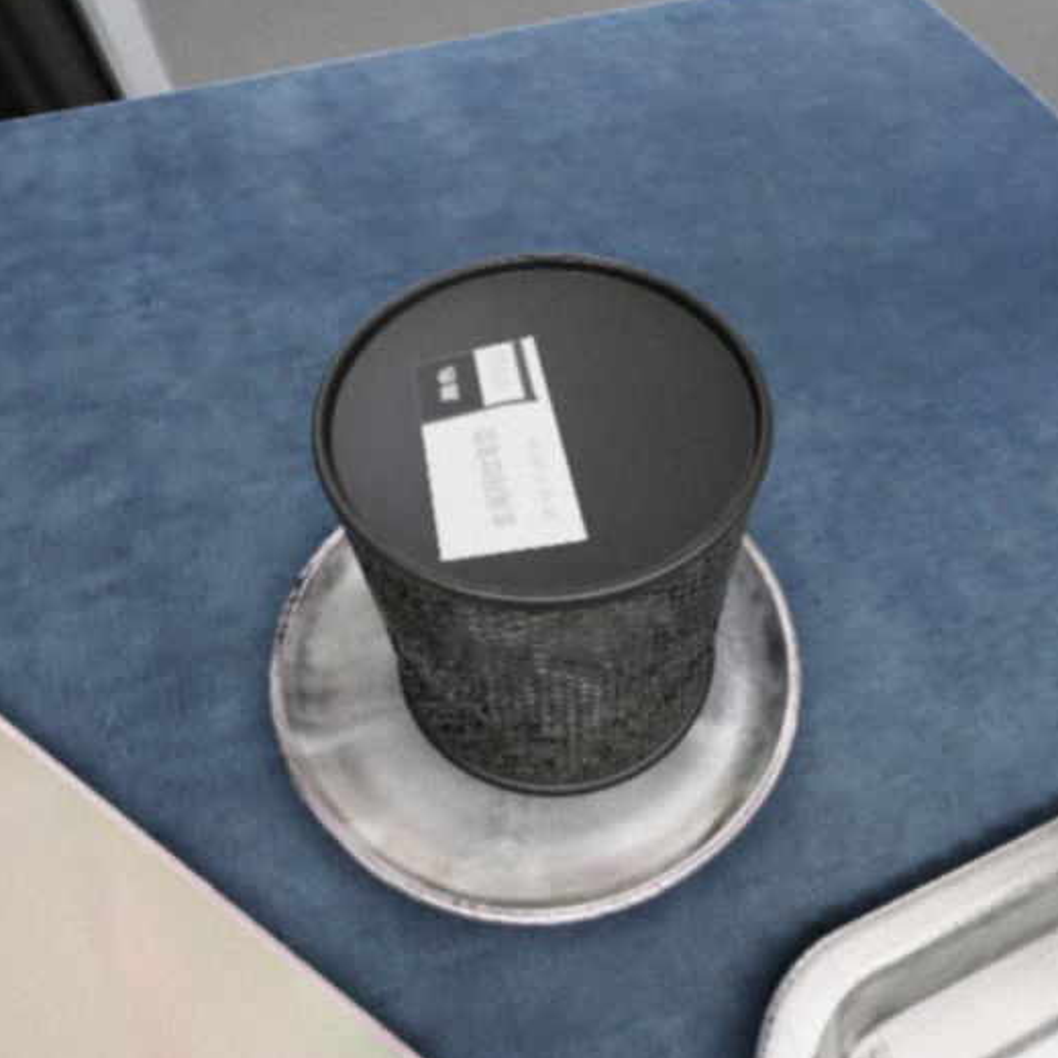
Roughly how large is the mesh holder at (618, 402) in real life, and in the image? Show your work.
Real span: about 12.3 cm
Edge pixels: (477, 261), (667, 754)
Apparent span = sqrt((667 - 477)^2 + (754 - 261)^2) = 528 px
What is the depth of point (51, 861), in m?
0.191
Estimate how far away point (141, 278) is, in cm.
31.1
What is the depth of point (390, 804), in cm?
20.7
